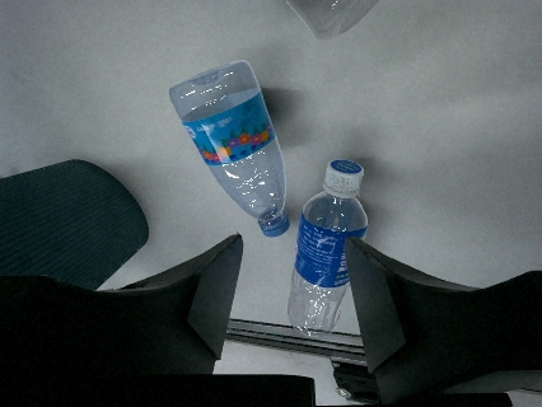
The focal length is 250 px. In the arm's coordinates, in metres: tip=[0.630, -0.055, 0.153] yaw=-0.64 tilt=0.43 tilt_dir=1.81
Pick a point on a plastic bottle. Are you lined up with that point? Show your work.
Plastic bottle: pixel (211, 104)
Going straight down, the gripper lands at: (326, 174)
Error right in the picture ≈ -0.076 m
Error up in the picture ≈ 0.055 m
Picture right, in the arm's axes = (cos(yaw), sin(yaw)) = (cos(-0.64), sin(-0.64)) = (0.802, -0.597)
Picture up, in the arm's axes = (-sin(yaw), cos(yaw)) = (0.597, 0.802)
Move = error right × picture right + error up × picture up = -0.076 × (0.802, -0.597) + 0.055 × (0.597, 0.802) = (-0.028, 0.089) m
Target = tip + move = (0.630, -0.055) + (-0.028, 0.089) = (0.602, 0.034) m
Length of the move = √((-0.028)² + 0.089²) = 0.093 m
Lined up (within 0.02 m)? 0.093 ≥ 0.02, so no
